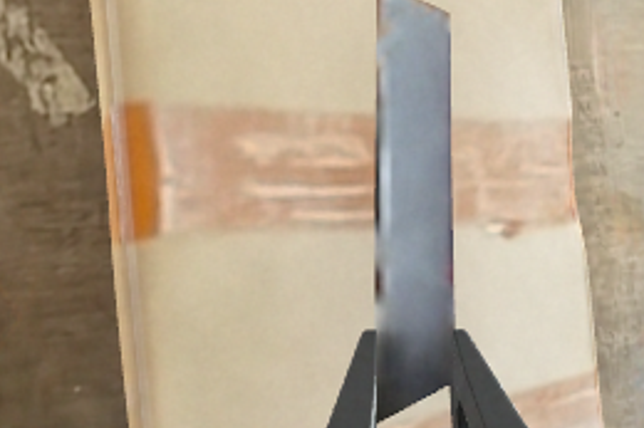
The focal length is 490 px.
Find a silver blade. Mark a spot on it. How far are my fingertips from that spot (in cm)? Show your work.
Where the fingertips would meet: at (413, 345), depth: about 12.1 cm
Silver blade: at (414, 77), depth: about 11.7 cm
Forward = object depth - fingertip depth = 11.7 - 12.1 = -0.4 cm
Right of the fingertips: about 0.0 cm
Down from the fingertips: about -6.4 cm
Distance = sqrt(forward^2 + right^2 + down^2) = sqrt((-0.4)^2 + 0.0^2 + (-6.4)^2) = 6.4 cm
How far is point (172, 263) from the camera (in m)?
0.15
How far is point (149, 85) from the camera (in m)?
0.15
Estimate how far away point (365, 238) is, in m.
0.17
